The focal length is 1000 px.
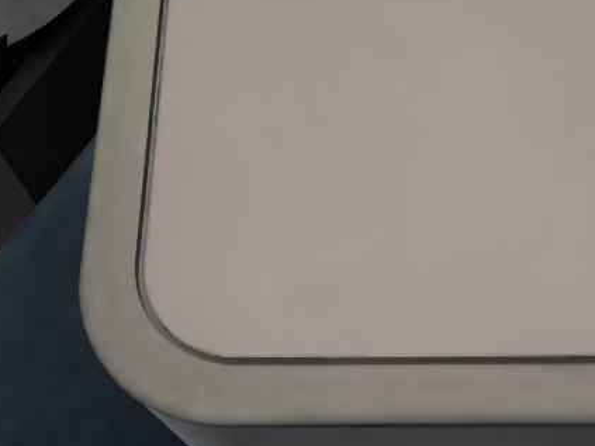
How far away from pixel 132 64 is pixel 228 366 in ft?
0.216

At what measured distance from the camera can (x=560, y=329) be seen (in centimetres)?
17.3

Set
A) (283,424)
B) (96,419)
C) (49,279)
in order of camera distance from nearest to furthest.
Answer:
(283,424), (96,419), (49,279)

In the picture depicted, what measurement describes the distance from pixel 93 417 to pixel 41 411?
0.062 ft

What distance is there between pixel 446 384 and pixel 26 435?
8.95 inches

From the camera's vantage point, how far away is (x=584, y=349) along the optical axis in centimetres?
17.1

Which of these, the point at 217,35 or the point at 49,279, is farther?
the point at 49,279

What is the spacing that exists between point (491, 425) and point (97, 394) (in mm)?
221

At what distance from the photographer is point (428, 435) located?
0.179 meters

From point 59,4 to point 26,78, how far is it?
34 millimetres

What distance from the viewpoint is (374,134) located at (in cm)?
19.1

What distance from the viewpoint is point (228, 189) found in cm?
18.9

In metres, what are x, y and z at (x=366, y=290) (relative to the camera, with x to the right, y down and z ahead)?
(0.012, 0.012, 0.178)

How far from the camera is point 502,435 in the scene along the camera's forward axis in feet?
0.584

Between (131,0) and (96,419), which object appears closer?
(131,0)

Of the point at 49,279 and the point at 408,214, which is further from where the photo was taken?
the point at 49,279

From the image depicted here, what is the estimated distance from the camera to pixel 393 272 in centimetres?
18.0

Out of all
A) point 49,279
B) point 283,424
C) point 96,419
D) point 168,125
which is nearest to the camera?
point 283,424

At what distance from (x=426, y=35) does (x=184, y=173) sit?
0.056 meters

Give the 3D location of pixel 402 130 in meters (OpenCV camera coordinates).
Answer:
(0.020, -0.018, 0.191)

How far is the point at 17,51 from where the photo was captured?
1.376 ft

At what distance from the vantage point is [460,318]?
175 mm

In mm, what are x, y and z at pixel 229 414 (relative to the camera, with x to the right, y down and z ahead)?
(-11, 32, 170)
